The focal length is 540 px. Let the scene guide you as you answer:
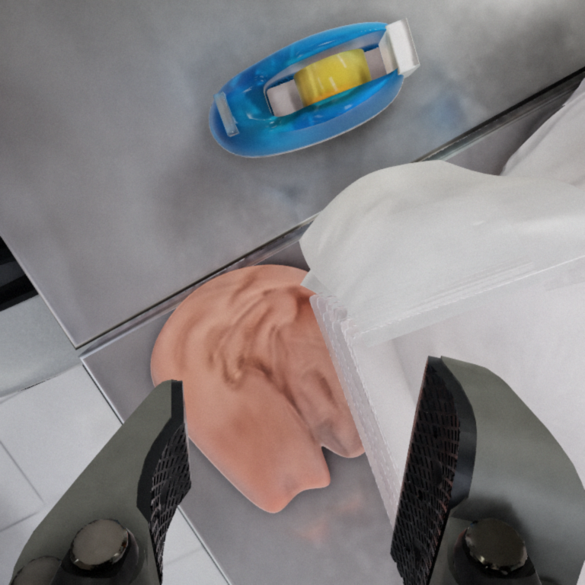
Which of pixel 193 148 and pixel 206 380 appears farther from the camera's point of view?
pixel 206 380

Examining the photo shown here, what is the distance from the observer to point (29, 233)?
1.153 ft

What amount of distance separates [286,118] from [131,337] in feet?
0.596

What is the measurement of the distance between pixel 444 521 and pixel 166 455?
0.052 m

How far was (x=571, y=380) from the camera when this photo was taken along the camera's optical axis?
277 mm

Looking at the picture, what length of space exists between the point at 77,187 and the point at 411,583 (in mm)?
310

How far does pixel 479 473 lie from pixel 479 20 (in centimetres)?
31.0

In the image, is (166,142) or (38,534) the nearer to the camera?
(38,534)

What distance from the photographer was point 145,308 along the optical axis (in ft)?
1.184

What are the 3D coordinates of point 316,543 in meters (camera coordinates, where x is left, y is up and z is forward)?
(-0.018, -0.186, 0.397)

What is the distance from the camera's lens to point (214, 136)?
1.046 feet

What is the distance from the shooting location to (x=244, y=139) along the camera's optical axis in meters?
0.292

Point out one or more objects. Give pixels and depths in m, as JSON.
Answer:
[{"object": "yellow tape roll", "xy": [336, 69], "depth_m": 0.264}, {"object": "blue tape dispenser", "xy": [257, 117], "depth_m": 0.284}]

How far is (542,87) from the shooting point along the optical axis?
321 mm

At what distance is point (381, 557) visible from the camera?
1.307 feet

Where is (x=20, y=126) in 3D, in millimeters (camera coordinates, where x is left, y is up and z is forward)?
(171, 104, 336)

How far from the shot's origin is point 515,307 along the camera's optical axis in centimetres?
26.9
